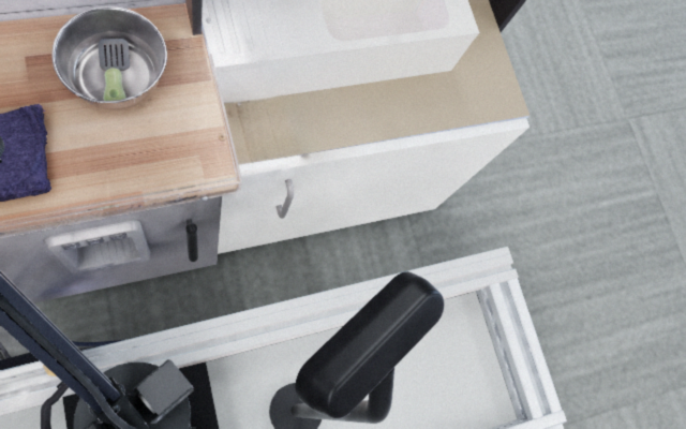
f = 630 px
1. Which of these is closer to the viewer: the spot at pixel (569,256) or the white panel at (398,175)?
The white panel at (398,175).
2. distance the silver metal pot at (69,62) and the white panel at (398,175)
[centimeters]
50 centimetres.
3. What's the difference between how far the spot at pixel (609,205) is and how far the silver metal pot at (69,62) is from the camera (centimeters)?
73 centimetres.
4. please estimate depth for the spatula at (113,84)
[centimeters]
71 centimetres.
